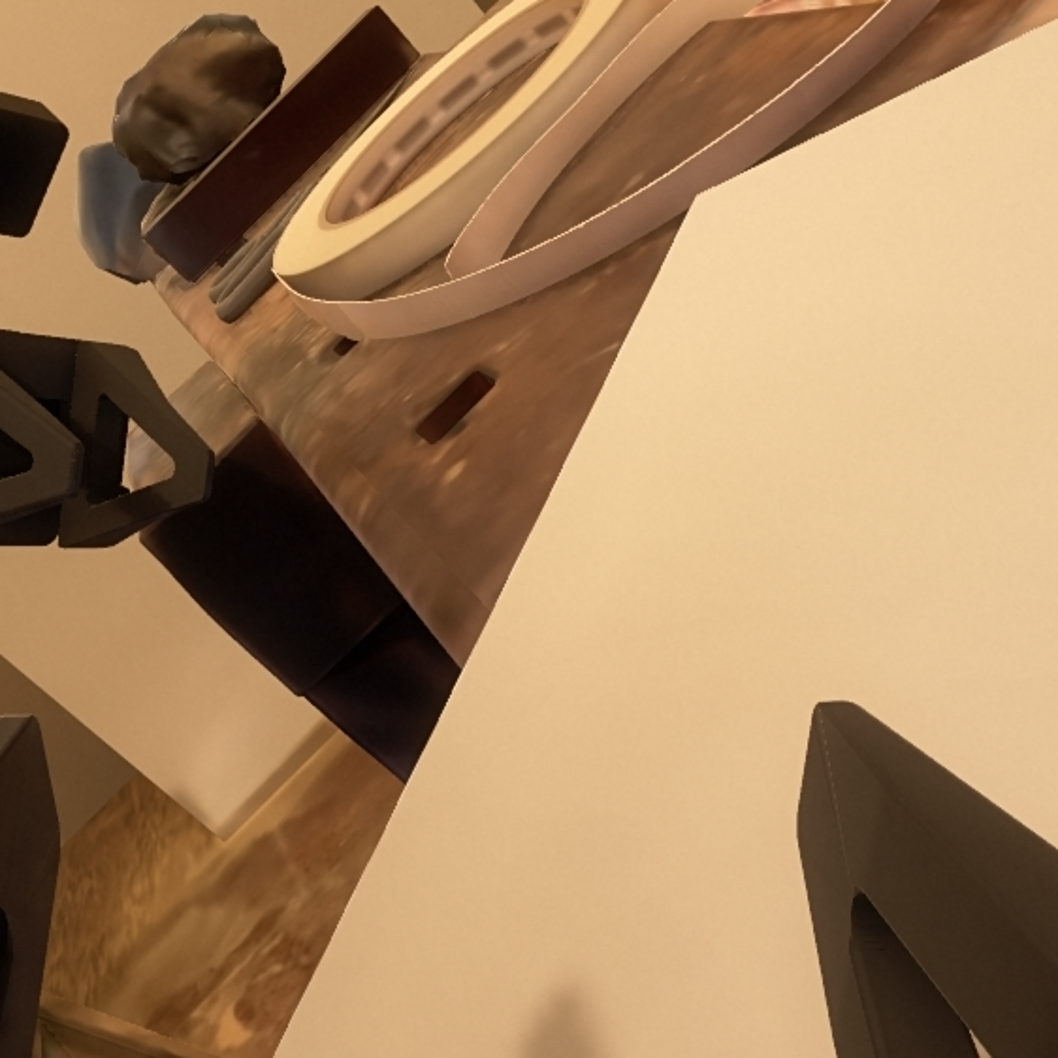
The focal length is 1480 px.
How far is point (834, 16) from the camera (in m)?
0.464
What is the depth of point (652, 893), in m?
0.205
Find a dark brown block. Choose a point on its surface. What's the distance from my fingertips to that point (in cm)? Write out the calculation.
Where the fingertips would meet: pixel (427, 766), depth ≈ 11.9 cm
Dark brown block: pixel (354, 61), depth ≈ 91.9 cm
Ahead = object depth - fingertip depth = 91.9 - 11.9 = 80.0 cm
Right of the fingertips ≈ -5.0 cm
Down from the fingertips ≈ -27.2 cm
Total distance = sqrt(ahead^2 + right^2 + down^2) = sqrt(80.0^2 + (-5.0)^2 + (-27.2)^2) = 84.6 cm
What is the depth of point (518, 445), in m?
0.394
